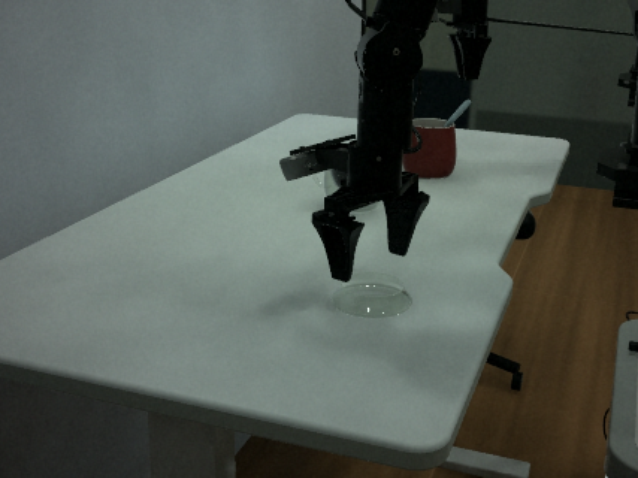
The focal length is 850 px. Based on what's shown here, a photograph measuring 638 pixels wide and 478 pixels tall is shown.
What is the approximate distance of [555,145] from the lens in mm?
1686

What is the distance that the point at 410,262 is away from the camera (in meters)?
1.074

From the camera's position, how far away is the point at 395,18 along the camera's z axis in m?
0.813

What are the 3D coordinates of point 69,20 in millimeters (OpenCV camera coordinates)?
(-344, -302, 1185)

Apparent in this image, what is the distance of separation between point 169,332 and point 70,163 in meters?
0.458

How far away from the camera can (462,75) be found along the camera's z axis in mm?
1434

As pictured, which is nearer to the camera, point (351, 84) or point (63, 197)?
point (63, 197)

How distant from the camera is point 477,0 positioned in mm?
1351

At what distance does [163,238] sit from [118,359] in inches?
13.38

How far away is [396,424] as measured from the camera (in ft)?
2.359

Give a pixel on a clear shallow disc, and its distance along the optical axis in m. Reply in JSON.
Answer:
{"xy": [383, 299], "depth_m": 0.911}

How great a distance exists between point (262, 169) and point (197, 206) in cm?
23.1

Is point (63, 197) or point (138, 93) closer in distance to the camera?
point (63, 197)

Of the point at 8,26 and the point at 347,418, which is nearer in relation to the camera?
the point at 347,418

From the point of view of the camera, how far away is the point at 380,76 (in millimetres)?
825

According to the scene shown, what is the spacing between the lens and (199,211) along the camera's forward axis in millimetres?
1249

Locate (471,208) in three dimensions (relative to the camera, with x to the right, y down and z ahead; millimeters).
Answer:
(231, -46, 1289)

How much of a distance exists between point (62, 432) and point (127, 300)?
1.504ft
